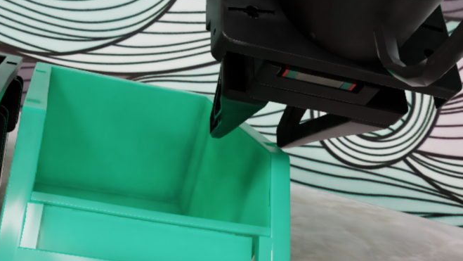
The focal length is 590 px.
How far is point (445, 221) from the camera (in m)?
0.569
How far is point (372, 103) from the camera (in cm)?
24.0
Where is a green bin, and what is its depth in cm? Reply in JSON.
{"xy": [185, 194], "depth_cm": 39.6}
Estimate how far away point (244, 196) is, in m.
0.292
